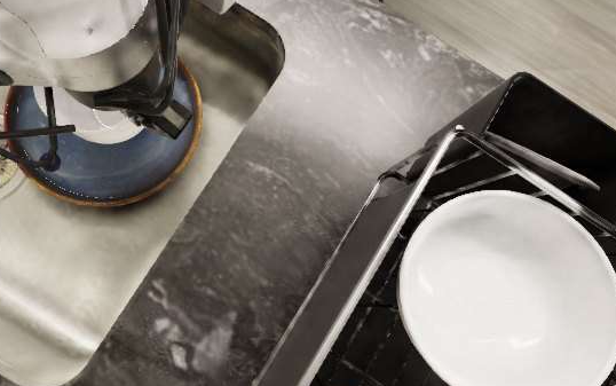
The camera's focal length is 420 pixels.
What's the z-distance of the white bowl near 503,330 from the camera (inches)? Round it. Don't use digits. Eleven inches
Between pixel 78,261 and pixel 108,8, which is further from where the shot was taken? Pixel 78,261
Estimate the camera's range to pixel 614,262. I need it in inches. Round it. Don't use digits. Eleven inches
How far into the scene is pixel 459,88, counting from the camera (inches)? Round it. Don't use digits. Seventeen inches
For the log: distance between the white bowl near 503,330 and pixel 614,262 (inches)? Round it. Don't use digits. Three inches
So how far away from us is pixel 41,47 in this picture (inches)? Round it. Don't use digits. Seven inches
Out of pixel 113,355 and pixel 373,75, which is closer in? Pixel 113,355
